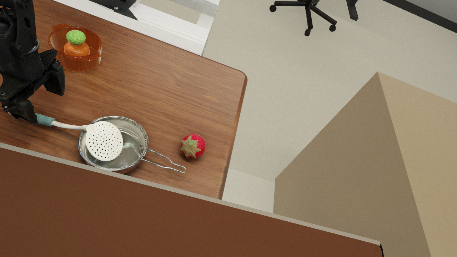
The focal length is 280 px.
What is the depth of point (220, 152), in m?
0.501
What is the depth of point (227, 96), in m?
0.592
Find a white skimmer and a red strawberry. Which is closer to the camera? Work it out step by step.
White skimmer: at (91, 130), depth ≈ 40.6 cm
Red strawberry: at (190, 144), depth ≈ 44.9 cm
Depths: 40.6 < 44.9
Closer: white skimmer
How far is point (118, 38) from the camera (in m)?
0.593
